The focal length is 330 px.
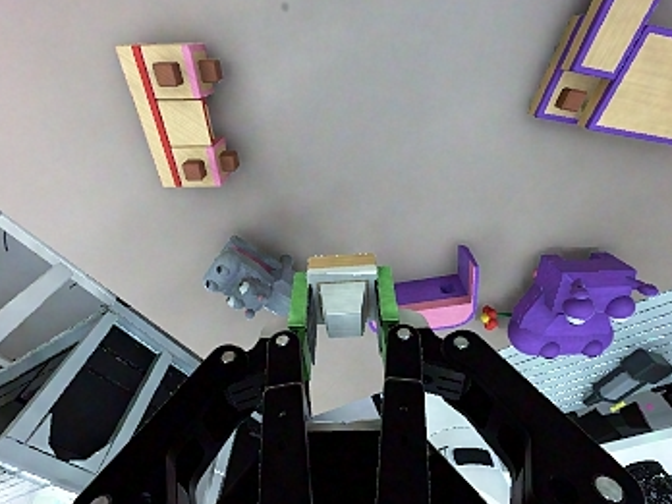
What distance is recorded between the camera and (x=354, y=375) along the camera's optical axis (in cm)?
45.2

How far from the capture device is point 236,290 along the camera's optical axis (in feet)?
0.93

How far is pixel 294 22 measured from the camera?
232mm

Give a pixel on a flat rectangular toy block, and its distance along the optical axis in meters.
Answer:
(659,105), 0.228 meters

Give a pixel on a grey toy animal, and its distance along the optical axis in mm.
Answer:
(246,271), 282 mm

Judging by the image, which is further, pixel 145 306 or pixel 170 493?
pixel 145 306

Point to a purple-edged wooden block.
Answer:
(607, 37)

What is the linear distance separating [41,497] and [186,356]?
66.7 centimetres

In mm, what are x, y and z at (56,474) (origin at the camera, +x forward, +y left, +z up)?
(997, 855, -683)

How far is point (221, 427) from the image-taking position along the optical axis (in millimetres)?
115

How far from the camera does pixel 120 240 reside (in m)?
0.33

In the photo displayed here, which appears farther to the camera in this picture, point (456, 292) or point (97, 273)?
point (97, 273)

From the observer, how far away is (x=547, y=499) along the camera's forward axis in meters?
0.07

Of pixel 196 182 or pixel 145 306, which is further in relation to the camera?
pixel 145 306

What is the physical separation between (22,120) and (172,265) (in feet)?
0.54

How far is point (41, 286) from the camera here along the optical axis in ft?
4.17

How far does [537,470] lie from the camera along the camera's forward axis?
75mm

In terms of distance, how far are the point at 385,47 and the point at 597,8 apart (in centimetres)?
13.2

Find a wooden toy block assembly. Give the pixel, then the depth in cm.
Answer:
[194, 80], 22.4 cm

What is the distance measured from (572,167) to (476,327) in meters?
0.20

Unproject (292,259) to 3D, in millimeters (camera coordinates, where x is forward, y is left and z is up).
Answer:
(341, 45, -9)
